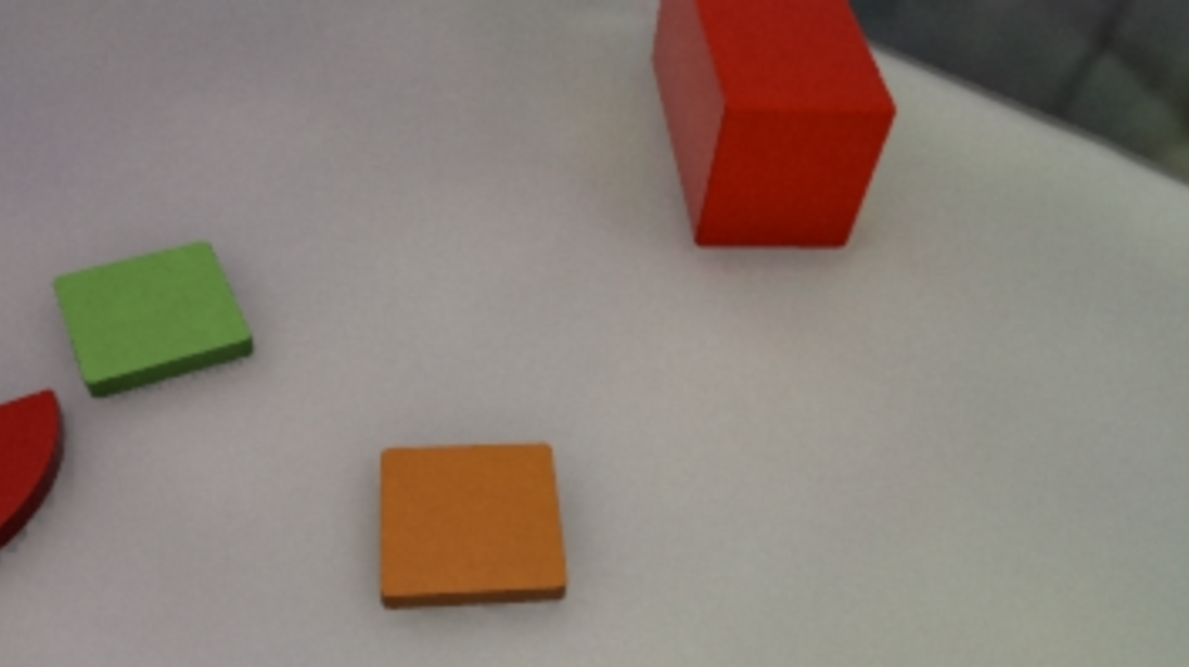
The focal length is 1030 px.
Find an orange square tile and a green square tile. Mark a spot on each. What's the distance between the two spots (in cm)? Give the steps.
Orange square tile: pixel (439, 554), depth ≈ 13.9 cm
Green square tile: pixel (122, 345), depth ≈ 15.6 cm
Gap across the image ≈ 5.9 cm
Depth gap = 15.6 − 13.9 = 1.7 cm
Total distance = √(gap across the image² + depth gap²) = √(5.9² + 1.7²) = 6.1 cm
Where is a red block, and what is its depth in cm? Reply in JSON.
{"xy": [786, 79], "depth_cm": 16.8}
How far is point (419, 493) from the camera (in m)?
0.14
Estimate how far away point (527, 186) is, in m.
0.19
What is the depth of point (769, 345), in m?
0.17
